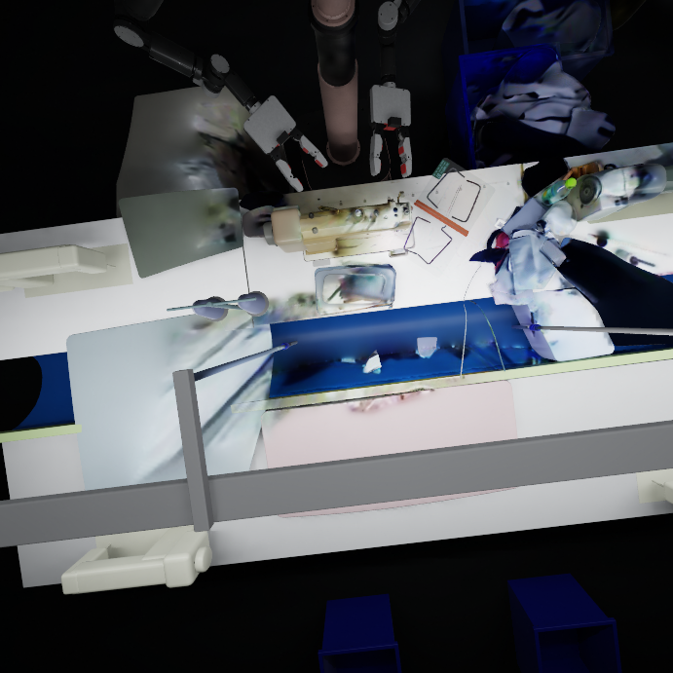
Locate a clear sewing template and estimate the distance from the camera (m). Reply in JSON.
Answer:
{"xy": [448, 230], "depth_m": 1.340}

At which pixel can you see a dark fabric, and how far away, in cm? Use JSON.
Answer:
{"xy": [616, 299], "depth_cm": 126.3}

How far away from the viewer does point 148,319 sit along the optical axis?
143.7 centimetres

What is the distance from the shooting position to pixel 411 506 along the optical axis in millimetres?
1436

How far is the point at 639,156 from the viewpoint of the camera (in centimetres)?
128.0

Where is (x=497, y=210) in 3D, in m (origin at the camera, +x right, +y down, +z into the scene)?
(0.678, -0.530, 1.326)

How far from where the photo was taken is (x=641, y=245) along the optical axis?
1296 millimetres

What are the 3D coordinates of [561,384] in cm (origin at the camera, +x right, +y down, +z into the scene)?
(97.7, 20.6, 137.2)

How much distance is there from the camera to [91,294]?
144.7 centimetres

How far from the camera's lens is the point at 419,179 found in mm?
1340

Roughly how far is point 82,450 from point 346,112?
1.855m

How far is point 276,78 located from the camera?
2079 millimetres

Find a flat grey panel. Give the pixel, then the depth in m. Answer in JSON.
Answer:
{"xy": [177, 221], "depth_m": 1.384}

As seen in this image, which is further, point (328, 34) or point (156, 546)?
point (156, 546)

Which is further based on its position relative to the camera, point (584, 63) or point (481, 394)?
point (584, 63)

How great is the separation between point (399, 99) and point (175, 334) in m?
1.245

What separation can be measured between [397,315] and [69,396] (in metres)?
1.674

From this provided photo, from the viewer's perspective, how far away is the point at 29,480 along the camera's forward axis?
1.534m

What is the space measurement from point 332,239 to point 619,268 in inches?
45.39

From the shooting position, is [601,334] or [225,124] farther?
[225,124]
